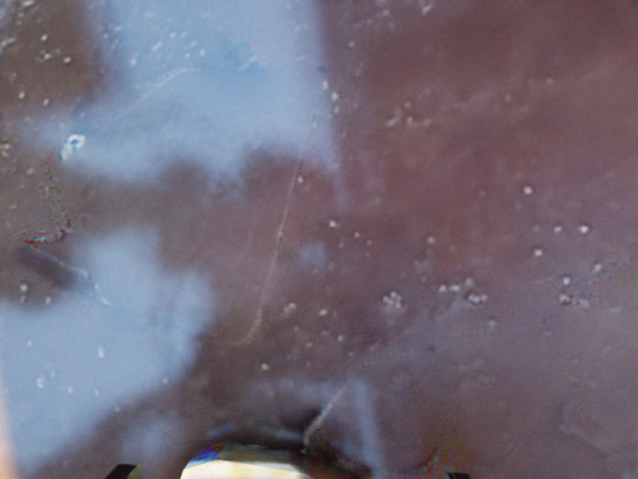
1. How far away does the spot at pixel (127, 465) sit from the point where this was shot? Report lengths in metres. Format: JSON
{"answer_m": 0.138}
2. If you stretched a string from the spot at pixel (120, 473) straight to the spot at pixel (216, 476), how long would it be? Report lengths in metres. Format: JSON
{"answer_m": 0.050}
3. What distance separates the spot at pixel (216, 476) from the camera? Report lengths in metres. Format: JSON
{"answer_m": 0.175}
4. Does the spot at pixel (237, 476) appear closer to the camera than the spot at pixel (120, 473) in this picture? Format: JSON
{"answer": false}
5. Work out how far the spot at pixel (293, 456) is from the camera's viewpoint. Report lengths in metres. Format: JSON
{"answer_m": 0.188}
6. What is the depth value of the spot at pixel (245, 471)? Report lengths in metres. Format: JSON
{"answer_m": 0.175}
7. Guess how far the spot at pixel (225, 471) is from the lens. Report lengths in metres. Format: JSON
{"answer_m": 0.176}
